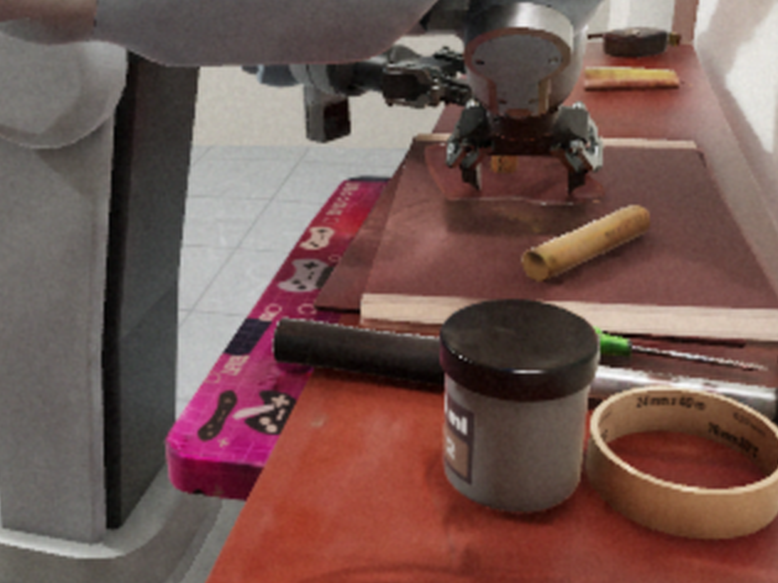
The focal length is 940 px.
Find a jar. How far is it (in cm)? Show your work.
Pixel: (495, 458)
Endpoints: (445, 440), (582, 452)
Size in pixels = √((582 − 445)² + (452 − 440)²) = 138 px
True size ≈ 6.4 cm
Depth = focal length × true size ÷ size in pixels = 940 × 6.4 ÷ 138 = 43.6 cm
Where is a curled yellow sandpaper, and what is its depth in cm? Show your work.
Pixel: (623, 82)
Endpoints: (585, 79), (679, 79)
Size in pixels = 679 − 585 = 94 px
True size ≈ 10.4 cm
Depth = focal length × true size ÷ size in pixels = 940 × 10.4 ÷ 94 = 104.0 cm
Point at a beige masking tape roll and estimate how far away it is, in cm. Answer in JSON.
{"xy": [710, 517], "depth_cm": 41.7}
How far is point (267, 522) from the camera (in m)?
0.452
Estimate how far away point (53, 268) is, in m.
0.816
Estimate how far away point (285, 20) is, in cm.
44.8
